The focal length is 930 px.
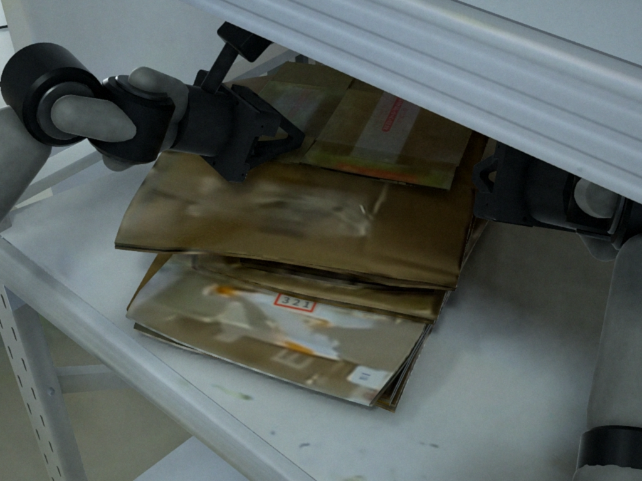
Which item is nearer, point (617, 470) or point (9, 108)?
point (617, 470)

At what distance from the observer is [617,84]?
0.344 metres

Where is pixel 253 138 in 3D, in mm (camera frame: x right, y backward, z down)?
(-56, -776, -85)

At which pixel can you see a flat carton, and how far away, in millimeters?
[294,348], 774 millimeters

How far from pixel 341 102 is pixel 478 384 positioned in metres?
0.327

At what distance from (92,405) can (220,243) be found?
1.368 metres

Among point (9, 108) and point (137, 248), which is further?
point (137, 248)

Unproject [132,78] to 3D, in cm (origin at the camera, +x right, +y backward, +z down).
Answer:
(-14.2, -70.5, -12.3)

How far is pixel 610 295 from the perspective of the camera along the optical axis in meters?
0.542

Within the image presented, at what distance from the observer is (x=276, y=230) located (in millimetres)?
795

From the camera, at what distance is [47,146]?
703 mm

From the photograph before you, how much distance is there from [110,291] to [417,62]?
0.546 m

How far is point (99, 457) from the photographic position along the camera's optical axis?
1941 millimetres

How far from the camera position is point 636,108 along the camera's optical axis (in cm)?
34.4

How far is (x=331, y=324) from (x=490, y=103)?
42.2cm

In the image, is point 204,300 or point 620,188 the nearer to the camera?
point 620,188

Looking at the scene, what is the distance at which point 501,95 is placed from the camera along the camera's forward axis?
0.386 m

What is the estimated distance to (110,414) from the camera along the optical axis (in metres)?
2.028
